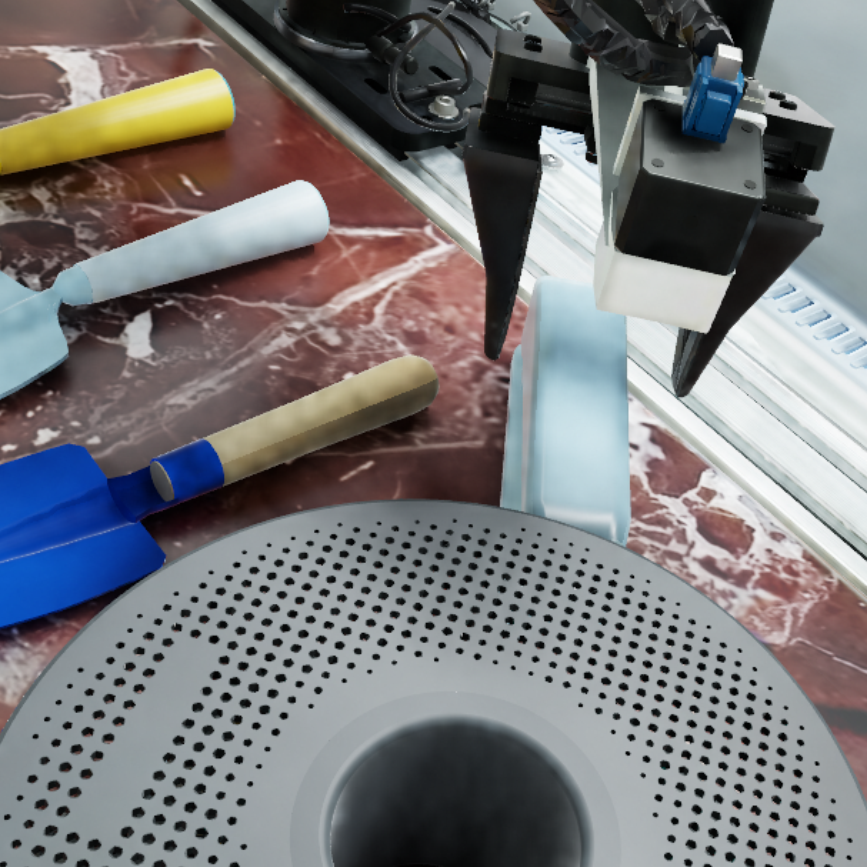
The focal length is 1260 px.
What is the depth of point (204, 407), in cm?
44.7
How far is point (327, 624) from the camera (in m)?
0.307
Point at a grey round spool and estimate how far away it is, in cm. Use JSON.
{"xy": [643, 844], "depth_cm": 28.0}
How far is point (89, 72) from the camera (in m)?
0.598
